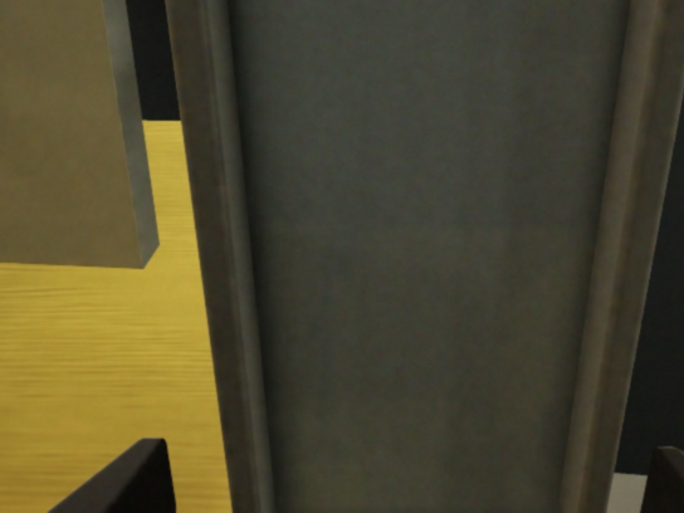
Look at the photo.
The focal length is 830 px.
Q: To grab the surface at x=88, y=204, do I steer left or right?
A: Left
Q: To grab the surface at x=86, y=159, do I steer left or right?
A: Left
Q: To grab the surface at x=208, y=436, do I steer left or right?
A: Left
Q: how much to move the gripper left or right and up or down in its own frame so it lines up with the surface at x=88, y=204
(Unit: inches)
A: Left 3.9 in and down 1.4 in
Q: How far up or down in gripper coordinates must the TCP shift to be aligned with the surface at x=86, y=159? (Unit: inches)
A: Down 0.8 in
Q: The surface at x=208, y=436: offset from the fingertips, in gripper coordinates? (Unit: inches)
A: Left 3.7 in, down 7.7 in and forward 8.5 in
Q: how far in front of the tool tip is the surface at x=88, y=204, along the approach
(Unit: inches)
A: 5.8 in
